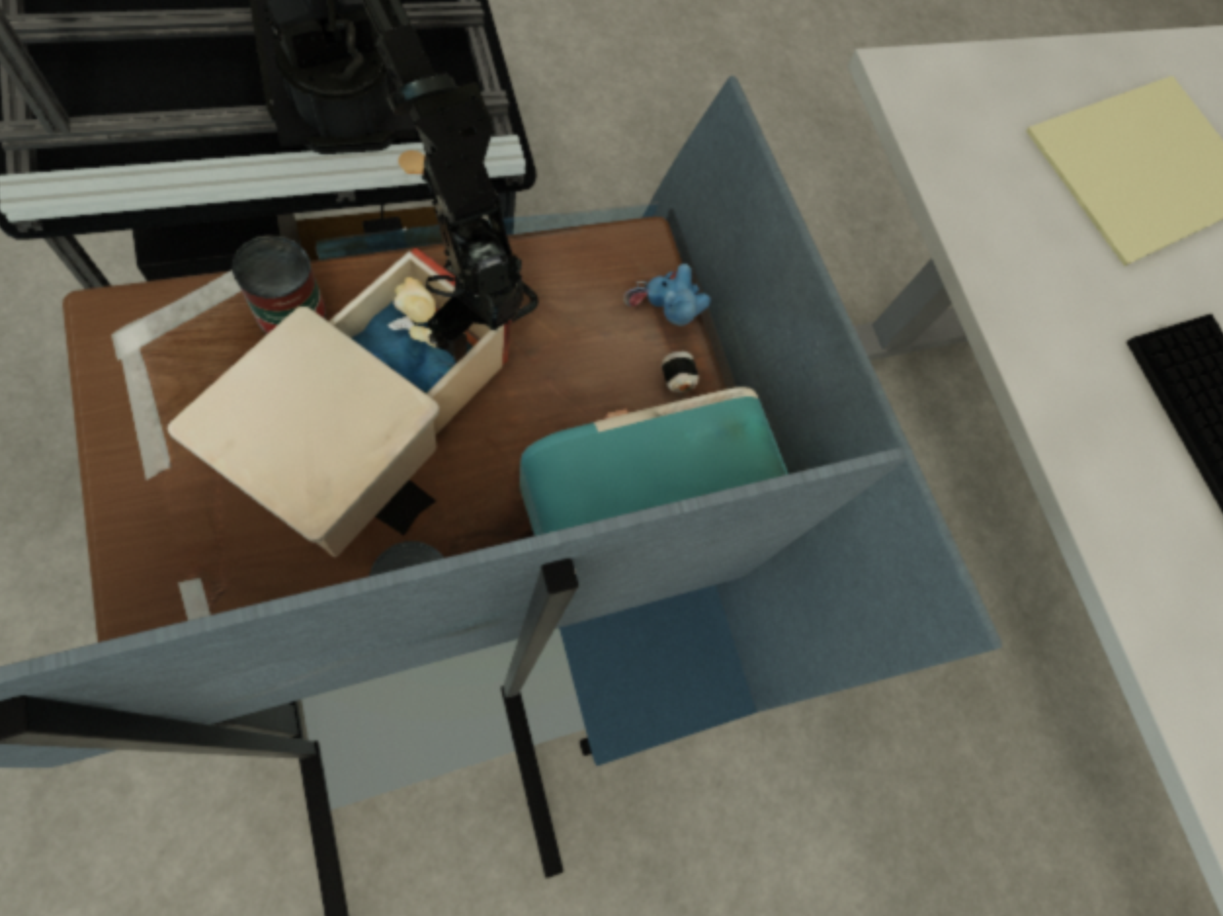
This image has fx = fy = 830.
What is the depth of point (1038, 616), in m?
1.624
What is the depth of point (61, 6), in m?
0.891
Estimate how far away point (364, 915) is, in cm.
120.5
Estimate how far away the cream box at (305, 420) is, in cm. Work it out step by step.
True size ≈ 20.0 cm
Endpoints: (232, 366), (424, 509)
Size in pixels = √((424 − 232)² + (509 − 366)²) = 239 px
Depth = focal length × true size ÷ size in pixels = 830 × 20.0 ÷ 239 = 69.5 cm
